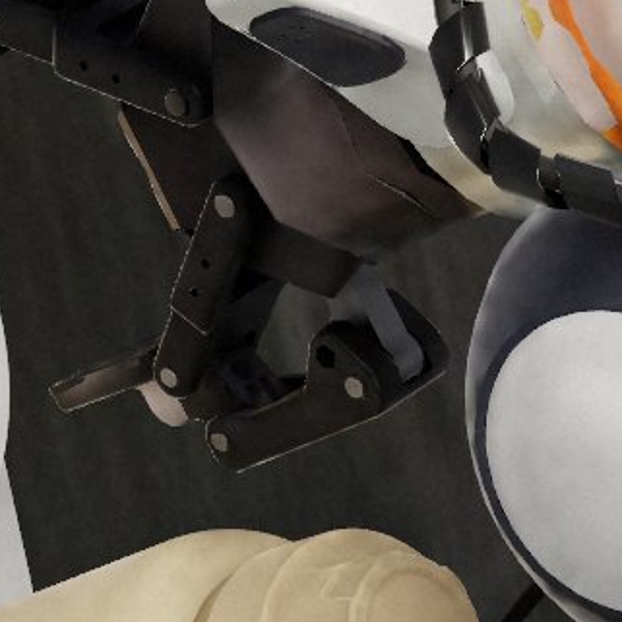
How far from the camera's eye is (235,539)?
1.319 m

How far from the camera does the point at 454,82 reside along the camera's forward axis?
1.132 meters

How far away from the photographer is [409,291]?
278.3 centimetres

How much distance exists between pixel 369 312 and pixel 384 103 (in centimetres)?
10.4

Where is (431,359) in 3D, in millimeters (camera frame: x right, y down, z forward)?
(27, 11, 1348)

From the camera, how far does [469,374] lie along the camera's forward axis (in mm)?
1158

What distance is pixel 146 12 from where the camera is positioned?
4.393ft

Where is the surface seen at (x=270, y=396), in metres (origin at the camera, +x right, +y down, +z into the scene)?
(-0.009, 0.020, 1.378)

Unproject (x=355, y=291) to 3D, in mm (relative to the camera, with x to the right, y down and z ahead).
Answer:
(10, -4, 1340)

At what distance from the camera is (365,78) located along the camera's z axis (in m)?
1.239

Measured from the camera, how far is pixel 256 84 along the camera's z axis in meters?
1.292

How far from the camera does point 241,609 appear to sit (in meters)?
1.281

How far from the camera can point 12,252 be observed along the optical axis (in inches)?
103.36
